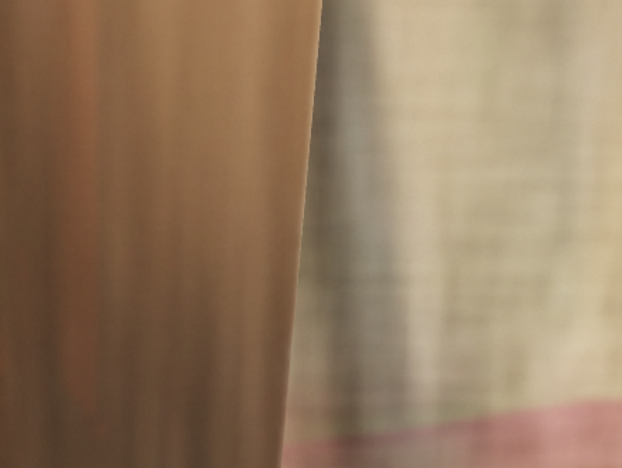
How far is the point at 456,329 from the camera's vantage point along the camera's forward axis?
0.460ft

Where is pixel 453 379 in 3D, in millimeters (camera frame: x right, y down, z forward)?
(20, 21, 142)

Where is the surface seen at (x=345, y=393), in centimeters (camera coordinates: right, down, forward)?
(0.5, 2.3, 14.0)

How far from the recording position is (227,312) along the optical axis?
104mm

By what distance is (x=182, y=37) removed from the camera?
95 millimetres

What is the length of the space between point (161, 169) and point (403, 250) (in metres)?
0.05

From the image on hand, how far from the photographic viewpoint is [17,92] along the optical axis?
0.10 metres

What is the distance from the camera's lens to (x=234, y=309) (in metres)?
0.10

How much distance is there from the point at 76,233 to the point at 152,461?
0.03 metres

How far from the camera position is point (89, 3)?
9.3 cm

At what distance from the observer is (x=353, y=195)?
0.434 feet

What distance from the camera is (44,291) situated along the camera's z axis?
10.3 centimetres

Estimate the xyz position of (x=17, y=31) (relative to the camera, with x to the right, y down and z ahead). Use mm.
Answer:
(-30, -20, 95)

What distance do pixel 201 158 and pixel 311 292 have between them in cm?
4.2

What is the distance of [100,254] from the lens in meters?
0.10
